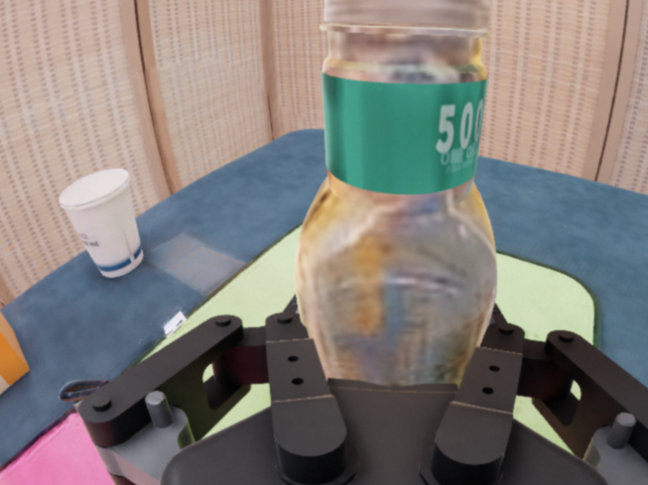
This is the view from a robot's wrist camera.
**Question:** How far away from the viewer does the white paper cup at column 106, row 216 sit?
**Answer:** Approx. 0.307 m.

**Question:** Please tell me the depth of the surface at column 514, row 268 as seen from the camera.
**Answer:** Approx. 0.301 m.

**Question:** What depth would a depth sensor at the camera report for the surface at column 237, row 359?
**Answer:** Approx. 0.109 m.

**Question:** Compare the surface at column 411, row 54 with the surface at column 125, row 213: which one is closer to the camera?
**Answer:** The surface at column 411, row 54.

